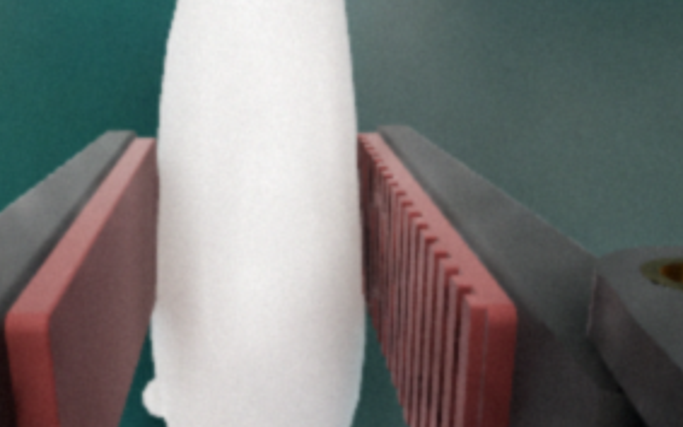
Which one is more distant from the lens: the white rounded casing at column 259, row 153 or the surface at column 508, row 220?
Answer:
white rounded casing at column 259, row 153
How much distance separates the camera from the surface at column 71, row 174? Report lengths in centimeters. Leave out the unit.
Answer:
9.3
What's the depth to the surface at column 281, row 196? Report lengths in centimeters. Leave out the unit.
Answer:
10.1
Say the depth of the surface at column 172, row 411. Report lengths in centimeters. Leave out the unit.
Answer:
10.8
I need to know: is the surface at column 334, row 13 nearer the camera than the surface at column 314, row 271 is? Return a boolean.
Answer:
false
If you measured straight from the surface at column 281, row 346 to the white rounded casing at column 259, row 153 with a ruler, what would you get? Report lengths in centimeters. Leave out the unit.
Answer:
2.4
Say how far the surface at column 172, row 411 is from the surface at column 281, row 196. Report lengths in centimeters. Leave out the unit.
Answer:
3.3
